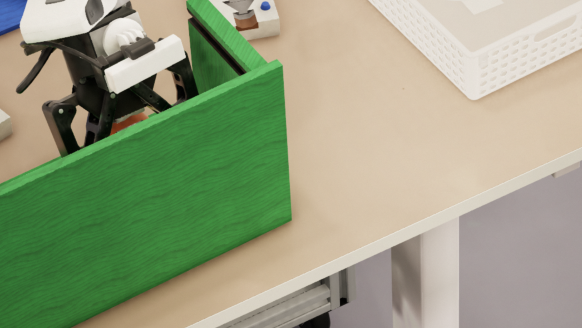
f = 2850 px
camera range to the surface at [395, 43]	9.3 ft
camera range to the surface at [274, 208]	8.7 ft
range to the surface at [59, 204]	8.1 ft
